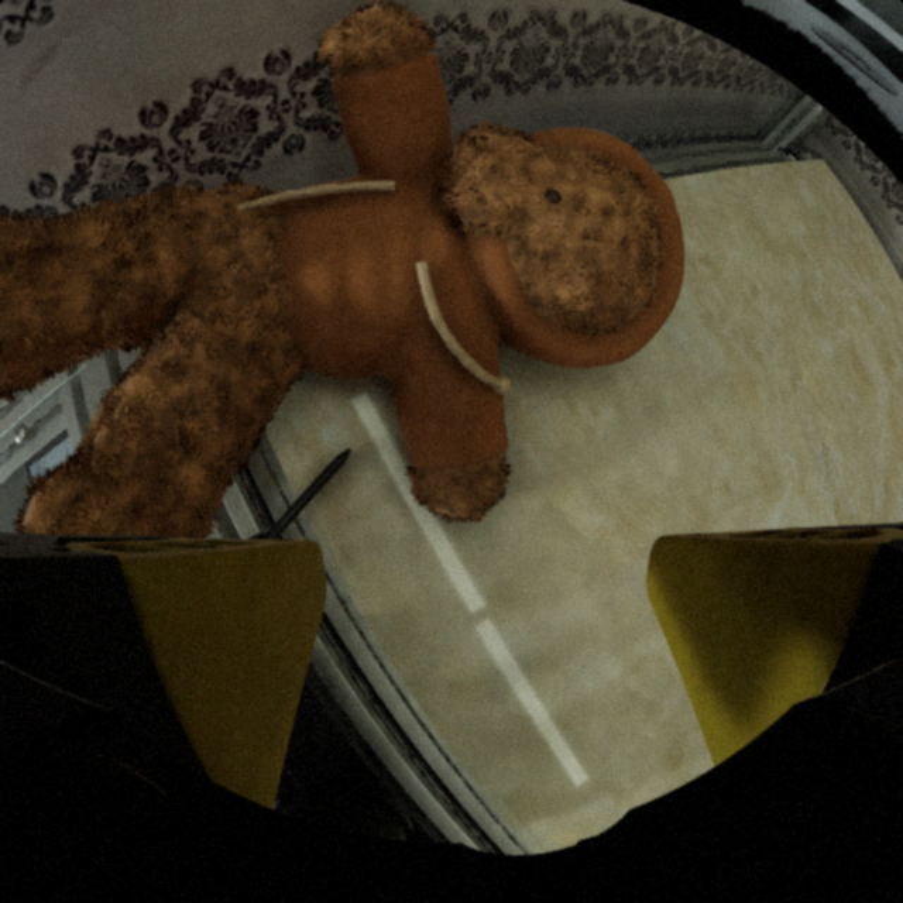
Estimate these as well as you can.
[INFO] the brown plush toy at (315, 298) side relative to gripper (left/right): Left.
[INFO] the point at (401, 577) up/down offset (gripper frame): 5.0 cm down.
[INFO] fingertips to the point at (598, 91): 35.1 cm.
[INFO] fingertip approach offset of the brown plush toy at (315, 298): 7.2 cm.
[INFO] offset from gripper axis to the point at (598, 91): 10.3 cm to the right and 26.3 cm up.
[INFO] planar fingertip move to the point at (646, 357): 10.3 cm to the right and 5.1 cm up.
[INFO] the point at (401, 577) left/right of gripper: Left.
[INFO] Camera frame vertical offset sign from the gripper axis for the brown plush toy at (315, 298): Up.
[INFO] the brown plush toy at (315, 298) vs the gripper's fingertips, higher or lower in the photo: Higher.
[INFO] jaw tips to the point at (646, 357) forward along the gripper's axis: 15.4 cm.
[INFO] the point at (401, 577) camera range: 19.4 cm.
